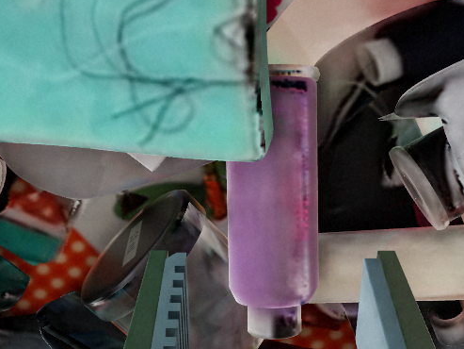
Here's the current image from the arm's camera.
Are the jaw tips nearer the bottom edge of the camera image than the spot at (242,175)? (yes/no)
yes
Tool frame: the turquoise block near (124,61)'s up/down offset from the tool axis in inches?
1.7 inches up
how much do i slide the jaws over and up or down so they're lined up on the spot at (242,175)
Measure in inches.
0.2 inches left and 0.3 inches up
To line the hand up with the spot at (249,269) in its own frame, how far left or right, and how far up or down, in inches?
0.2 inches left and 0.5 inches down
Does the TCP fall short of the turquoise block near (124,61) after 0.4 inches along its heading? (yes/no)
yes
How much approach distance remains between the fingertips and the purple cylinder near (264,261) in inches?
0.9 inches
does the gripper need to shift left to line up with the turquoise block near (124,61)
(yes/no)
yes
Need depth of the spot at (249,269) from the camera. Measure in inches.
6.3 inches
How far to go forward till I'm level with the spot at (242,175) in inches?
1.4 inches
